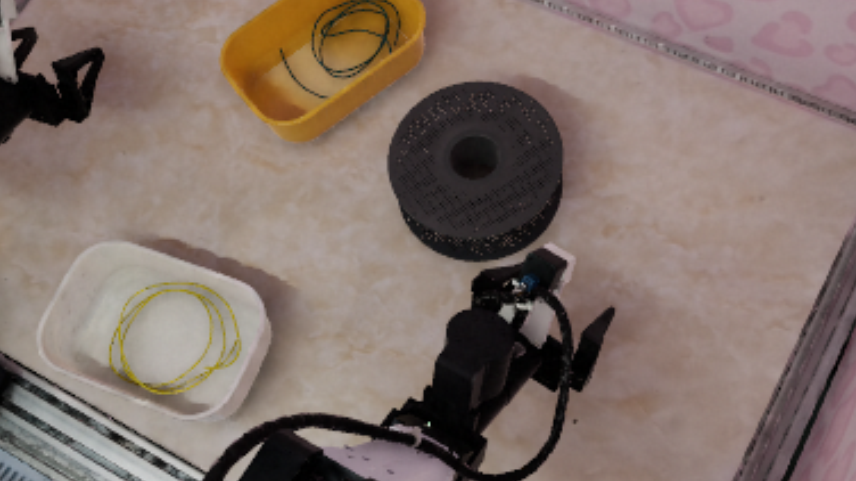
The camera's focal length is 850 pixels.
The width of the dark grey spool @ (497, 131) is about 196 mm.
